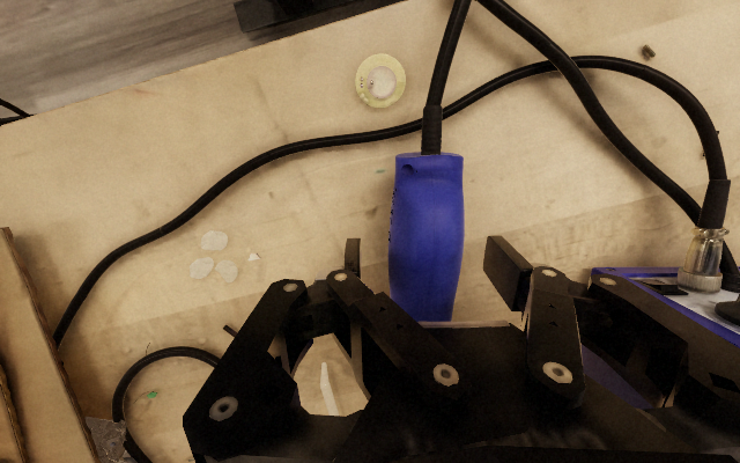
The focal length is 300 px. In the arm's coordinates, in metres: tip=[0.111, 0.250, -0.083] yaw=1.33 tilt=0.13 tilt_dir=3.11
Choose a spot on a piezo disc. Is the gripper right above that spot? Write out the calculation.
Piezo disc: at (380, 86)
Going straight down, the gripper lands at: (417, 240)
Error right in the image: about -0.021 m
Error up in the image: about 0.087 m
Image right, in the arm's axes = (cos(yaw), sin(yaw)) = (cos(1.33), sin(1.33)) = (0.238, 0.971)
Image up, in the arm's axes = (-sin(yaw), cos(yaw)) = (-0.971, 0.238)
Move = error right * image right + error up * image up = -0.021 * (0.238, 0.971) + 0.087 * (-0.971, 0.238) = (-0.089, 0.000) m
Goal = tip + move = (0.111, 0.250) + (-0.089, 0.000) = (0.022, 0.250) m
Length of the move = sqrt((-0.089)^2 + 0.000^2) = 0.089 m
Lined up (within 0.02 m)? 0.089 >= 0.02, so no
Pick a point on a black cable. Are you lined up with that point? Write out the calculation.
Black cable: at (597, 116)
Going straight down, the gripper lands at: (417, 240)
Error right in the image: about 0.092 m
Error up in the image: about 0.069 m
Image right, in the arm's axes = (cos(yaw), sin(yaw)) = (cos(1.33), sin(1.33)) = (0.238, 0.971)
Image up, in the arm's axes = (-sin(yaw), cos(yaw)) = (-0.971, 0.238)
Move = error right * image right + error up * image up = 0.092 * (0.238, 0.971) + 0.069 * (-0.971, 0.238) = (-0.045, 0.106) m
Goal = tip + move = (0.111, 0.250) + (-0.045, 0.106) = (0.066, 0.356) m
Length of the move = sqrt((-0.045)^2 + 0.106^2) = 0.115 m
Lined up (within 0.02 m)? 0.115 >= 0.02, so no
